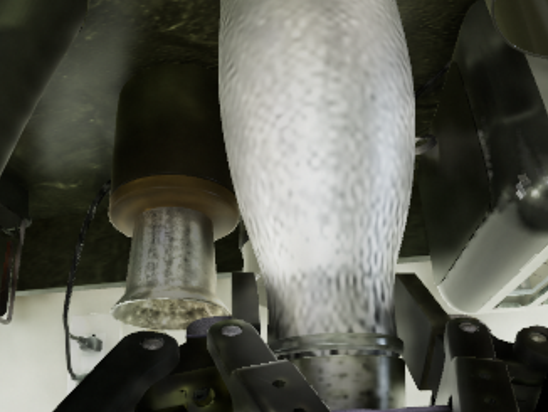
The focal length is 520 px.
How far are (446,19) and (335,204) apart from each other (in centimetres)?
30.6

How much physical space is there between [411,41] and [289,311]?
1.085ft

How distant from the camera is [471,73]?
34.2cm

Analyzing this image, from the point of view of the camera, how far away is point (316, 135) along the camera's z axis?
146 millimetres

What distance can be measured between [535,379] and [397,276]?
0.058 metres

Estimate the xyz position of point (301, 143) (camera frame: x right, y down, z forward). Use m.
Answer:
(0.008, -0.017, 0.146)

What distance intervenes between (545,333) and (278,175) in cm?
8.5

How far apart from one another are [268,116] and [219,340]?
6.9cm

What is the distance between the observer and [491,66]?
0.325 metres

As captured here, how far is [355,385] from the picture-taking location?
0.126 metres

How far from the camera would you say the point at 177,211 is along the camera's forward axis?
15.09 inches

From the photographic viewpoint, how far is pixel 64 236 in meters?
0.638

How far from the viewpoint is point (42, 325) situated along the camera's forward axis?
1.991ft

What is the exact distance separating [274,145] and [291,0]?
0.051 m

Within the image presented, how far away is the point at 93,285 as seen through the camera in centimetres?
60.2

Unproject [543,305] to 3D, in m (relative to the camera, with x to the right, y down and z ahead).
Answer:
(0.253, 0.085, 0.439)

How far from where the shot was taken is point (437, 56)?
0.421 metres

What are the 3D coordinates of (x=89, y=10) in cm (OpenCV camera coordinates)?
(-13.4, -14.9, 35.9)
